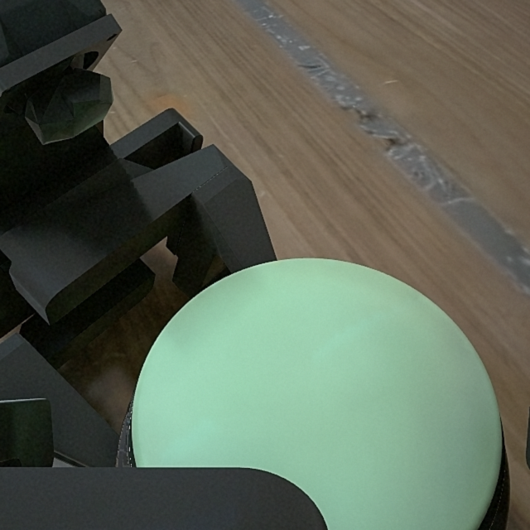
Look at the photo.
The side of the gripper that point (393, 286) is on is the right.
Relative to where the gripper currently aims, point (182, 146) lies 33 mm to the left and 61 mm up.
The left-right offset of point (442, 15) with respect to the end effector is 114 mm to the right.
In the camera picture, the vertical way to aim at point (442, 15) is up.
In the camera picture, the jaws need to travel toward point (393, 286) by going up.
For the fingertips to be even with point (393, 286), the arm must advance 14 mm.
